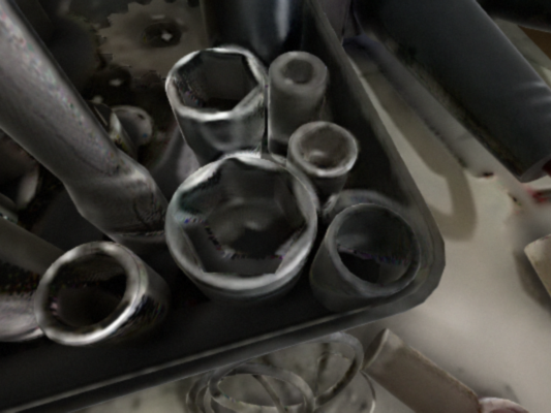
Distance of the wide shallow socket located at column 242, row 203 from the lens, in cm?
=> Somewhere near 9.3 cm.
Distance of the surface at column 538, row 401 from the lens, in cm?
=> Somewhere near 8.1 cm.
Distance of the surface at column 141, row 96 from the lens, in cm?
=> Somewhere near 12.1 cm.
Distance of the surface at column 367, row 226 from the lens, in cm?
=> Somewhere near 7.6 cm.
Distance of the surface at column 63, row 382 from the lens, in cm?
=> Somewhere near 7.9 cm.
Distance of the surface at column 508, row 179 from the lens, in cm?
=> Somewhere near 11.2 cm.
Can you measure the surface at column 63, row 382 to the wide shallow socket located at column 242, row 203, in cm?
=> Estimated: 6.3 cm.
